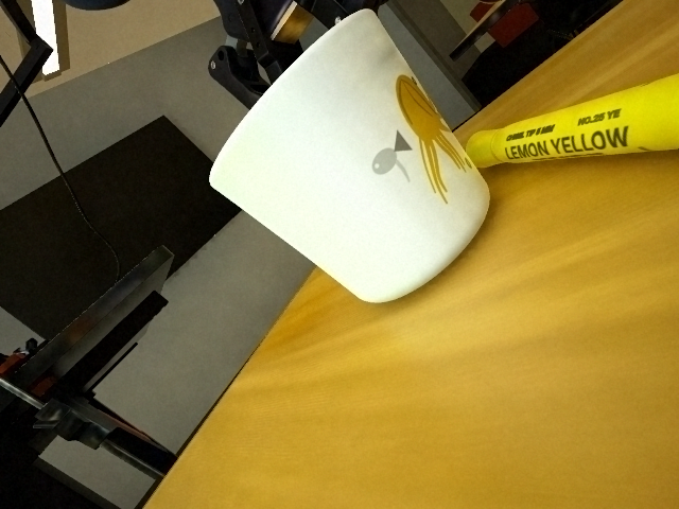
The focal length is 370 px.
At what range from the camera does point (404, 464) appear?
8.7 centimetres

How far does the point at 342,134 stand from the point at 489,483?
3.91 inches

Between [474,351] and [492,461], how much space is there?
3.1cm

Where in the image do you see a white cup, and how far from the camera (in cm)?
(314, 159), 12.0 cm

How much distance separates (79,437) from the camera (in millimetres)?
350

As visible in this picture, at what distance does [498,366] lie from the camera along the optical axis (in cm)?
8.8

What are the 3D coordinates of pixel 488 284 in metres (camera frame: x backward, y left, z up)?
(-0.116, -0.047, -0.010)

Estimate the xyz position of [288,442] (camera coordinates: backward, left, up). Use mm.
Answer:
(-137, 19, -70)

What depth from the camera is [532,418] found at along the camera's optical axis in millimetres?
72

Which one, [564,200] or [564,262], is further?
[564,200]

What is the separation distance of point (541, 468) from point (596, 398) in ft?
0.052

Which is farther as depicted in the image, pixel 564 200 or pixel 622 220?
pixel 564 200

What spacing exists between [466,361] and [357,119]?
80 millimetres

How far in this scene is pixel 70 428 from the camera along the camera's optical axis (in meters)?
0.339

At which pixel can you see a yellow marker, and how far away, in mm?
(616, 127), 99 mm

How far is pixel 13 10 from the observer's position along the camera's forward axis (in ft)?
1.875

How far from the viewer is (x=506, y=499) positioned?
0.210 feet

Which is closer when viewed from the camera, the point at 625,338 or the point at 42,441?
the point at 625,338

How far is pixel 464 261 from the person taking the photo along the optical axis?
13.9 centimetres
